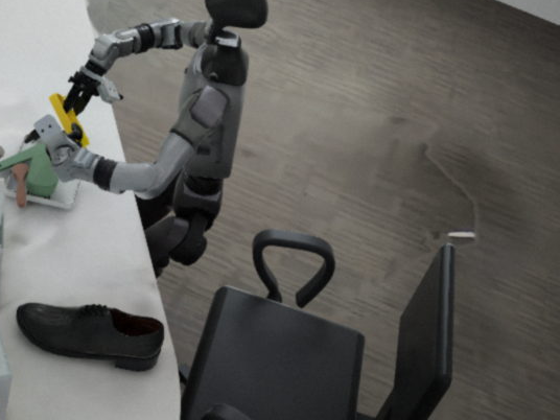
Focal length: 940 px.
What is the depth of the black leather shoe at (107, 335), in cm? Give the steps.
Real span ~ 29.3 cm
Edges: (15, 315), (160, 347)
Span in the image = sqrt((160 - 15)**2 + (347 - 315)**2) = 148 px
Distance = focal length * real span / span in the image = 940 * 29.3 / 148 = 186.1 cm
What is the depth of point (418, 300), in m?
2.29
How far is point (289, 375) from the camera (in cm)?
234.8
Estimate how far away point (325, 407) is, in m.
2.30
